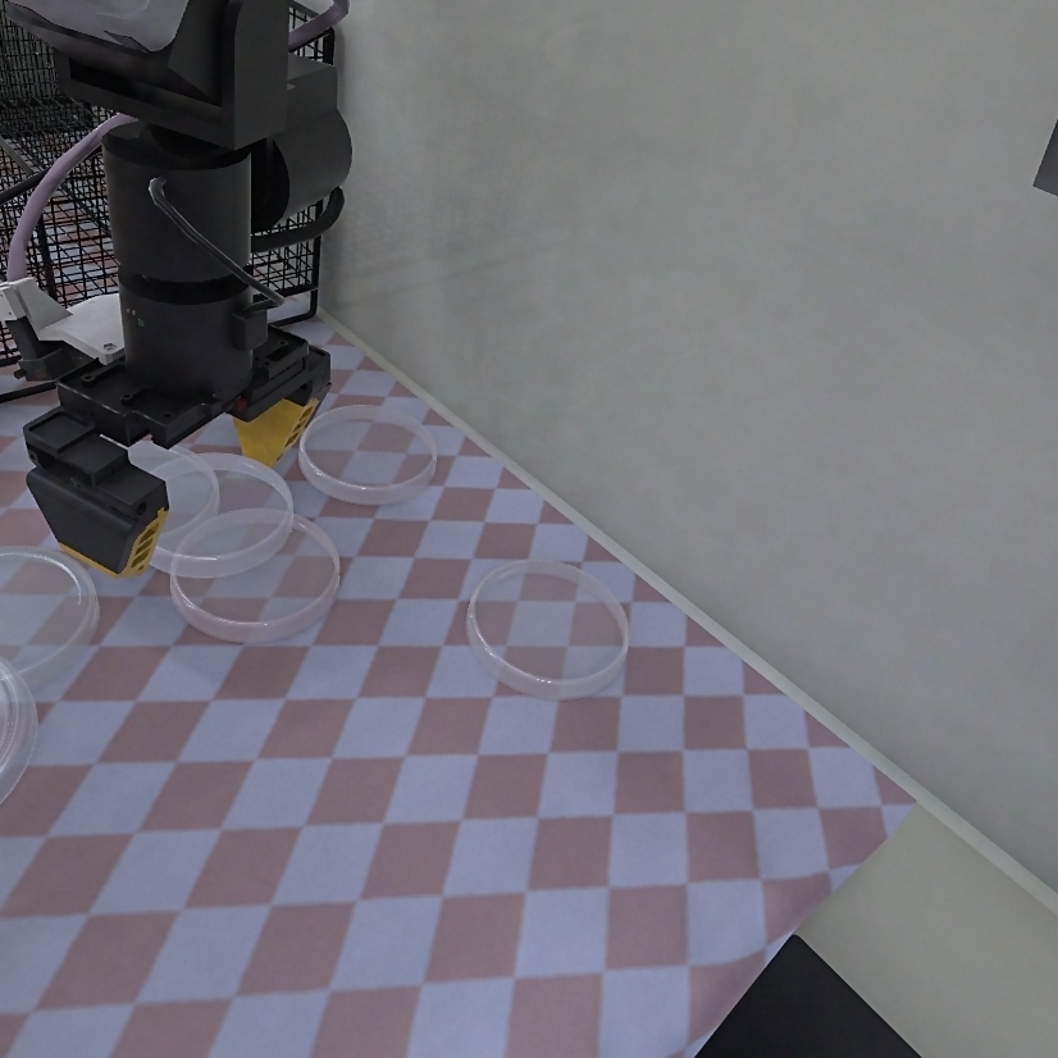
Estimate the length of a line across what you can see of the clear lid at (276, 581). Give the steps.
Physical size ≈ 8.1 cm
Edges: (190, 624), (337, 552)
Apparent size = √((337 − 190)² + (624 − 552)²) = 164 px
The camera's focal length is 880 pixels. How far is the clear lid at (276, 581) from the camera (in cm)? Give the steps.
Depth = focal length × physical size ÷ apparent size = 880 × 8.1 ÷ 164 = 43.5 cm
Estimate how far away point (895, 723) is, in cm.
41.9
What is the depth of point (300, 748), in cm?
38.8
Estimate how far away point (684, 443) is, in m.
0.458
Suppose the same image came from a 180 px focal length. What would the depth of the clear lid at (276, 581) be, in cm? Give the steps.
Depth = focal length × physical size ÷ apparent size = 180 × 8.1 ÷ 164 = 8.9 cm
